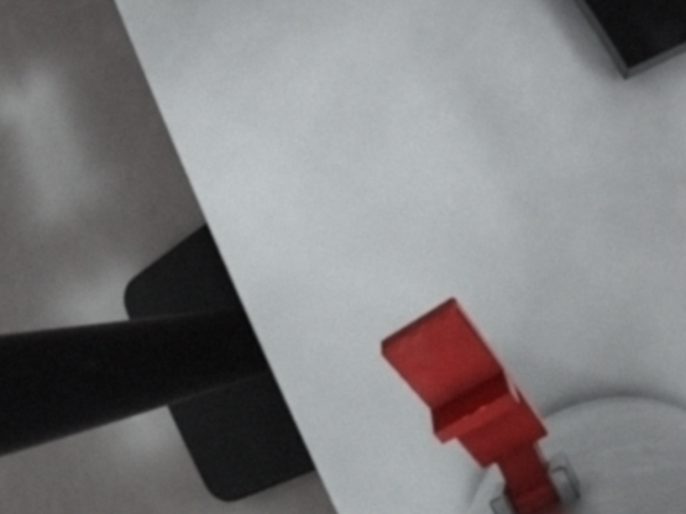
Which is at a greater distance from the camera, the spot at pixel <309, 114> or the spot at pixel <57, 199>?
=> the spot at pixel <57, 199>
whats closer to the camera the spot at pixel <192, 307> or the spot at pixel <324, 303>
=> the spot at pixel <324, 303>
Let me know the depth of the spot at pixel <643, 93>. Report lengths in mm.
=> 253 mm
I need to know which of the spot at pixel <518, 260> and the spot at pixel <288, 15> is farther from the camera.
=> the spot at pixel <288, 15>
Not the pixel distance, the real one: how far is the spot at pixel <309, 114> from the spot at pixel <324, 303> (mm)?
=> 109 mm
